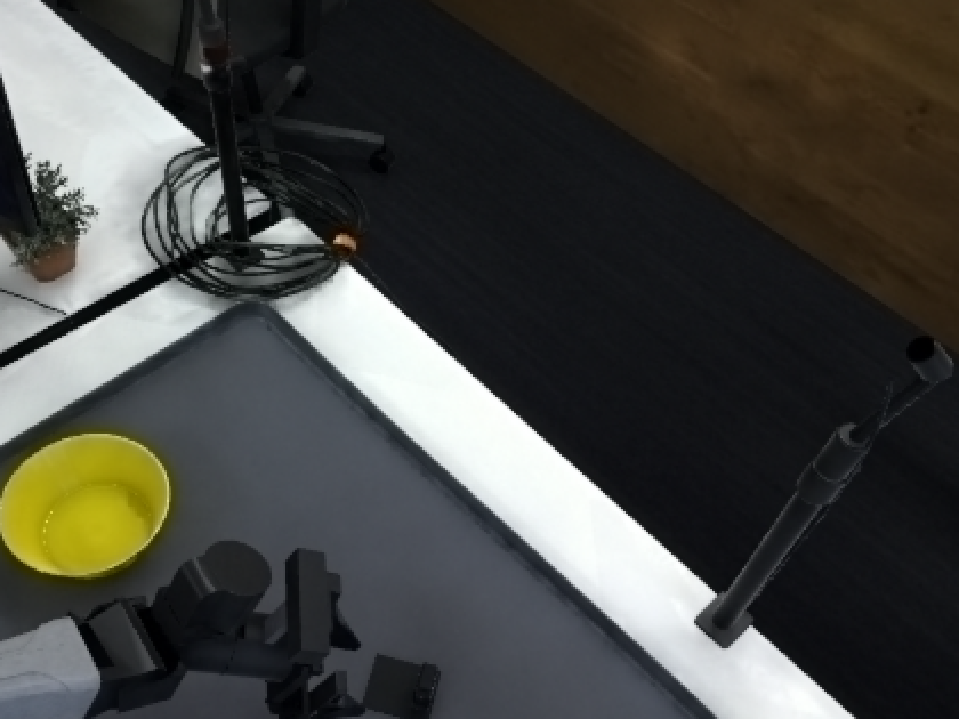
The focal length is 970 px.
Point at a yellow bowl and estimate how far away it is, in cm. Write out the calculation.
Position in the image: (110, 507)
Edges: (0, 505), (168, 505)
Apparent size = 168 - 0 = 168 px
Physical size ≈ 17.5 cm
Distance from the camera = focal length · physical size / apparent size = 970 · 17.5 / 168 = 101.0 cm
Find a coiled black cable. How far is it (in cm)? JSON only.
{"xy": [263, 293], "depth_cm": 129.1}
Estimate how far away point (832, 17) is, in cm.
212.5
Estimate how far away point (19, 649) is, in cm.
69.2
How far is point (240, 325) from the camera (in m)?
1.278
